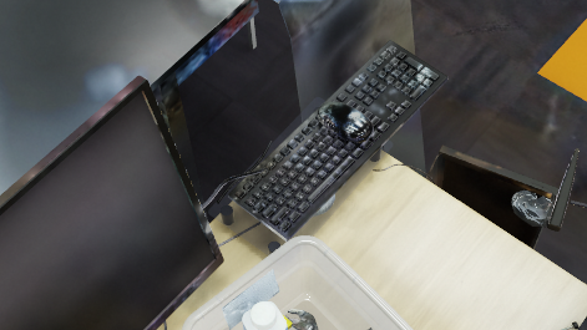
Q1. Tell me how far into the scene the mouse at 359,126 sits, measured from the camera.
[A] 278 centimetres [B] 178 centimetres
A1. B

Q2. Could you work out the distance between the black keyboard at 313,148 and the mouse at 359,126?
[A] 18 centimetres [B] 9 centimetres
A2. B

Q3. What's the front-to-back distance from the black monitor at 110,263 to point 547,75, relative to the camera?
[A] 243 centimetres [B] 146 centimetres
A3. B

